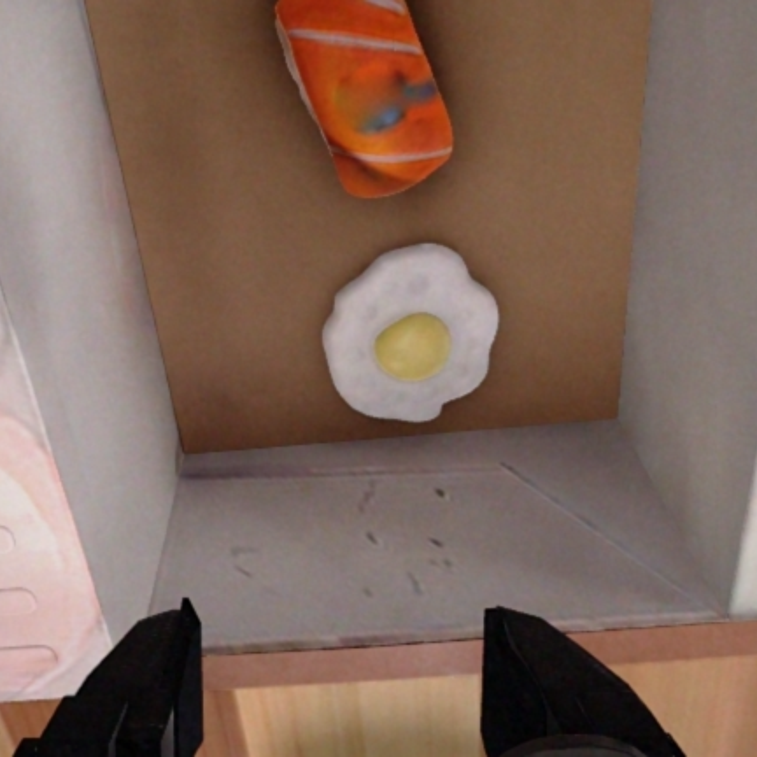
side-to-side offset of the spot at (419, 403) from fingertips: Probably 3.0 centimeters to the right.
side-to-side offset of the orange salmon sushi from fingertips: Probably 0.8 centimeters to the right.
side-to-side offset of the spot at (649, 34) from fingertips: Probably 8.4 centimeters to the right.
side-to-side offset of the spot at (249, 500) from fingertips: Probably 2.4 centimeters to the left.
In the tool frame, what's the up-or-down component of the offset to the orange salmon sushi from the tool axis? About 10.6 centimeters up.
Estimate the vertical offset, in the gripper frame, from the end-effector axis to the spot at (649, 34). Moving 13.3 centimeters up aligns it.
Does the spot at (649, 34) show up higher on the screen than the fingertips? Yes.
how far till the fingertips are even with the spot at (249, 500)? That'd be 11.5 centimeters.
